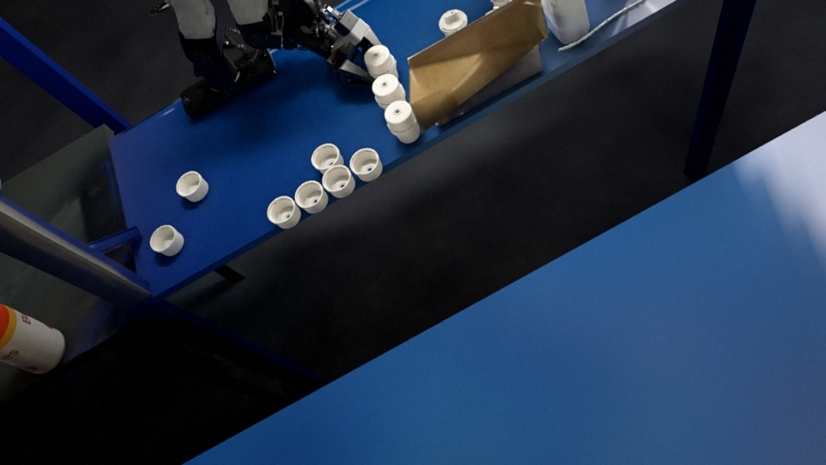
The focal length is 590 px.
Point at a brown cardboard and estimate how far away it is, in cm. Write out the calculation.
Location: (478, 68)
Edges: (408, 100), (545, 24)
Size in the image = √((545 - 408)² + (100 - 24)²) = 157 px
Actual size ≈ 24.6 cm
Distance = focal length · actual size / size in the image = 590 · 24.6 / 157 = 92.4 cm
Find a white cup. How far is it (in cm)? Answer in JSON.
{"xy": [196, 188], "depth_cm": 110.5}
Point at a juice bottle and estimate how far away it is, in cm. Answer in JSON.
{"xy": [23, 342], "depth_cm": 96.8}
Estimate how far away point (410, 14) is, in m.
1.136
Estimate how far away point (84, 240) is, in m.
1.156
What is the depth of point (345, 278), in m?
1.768
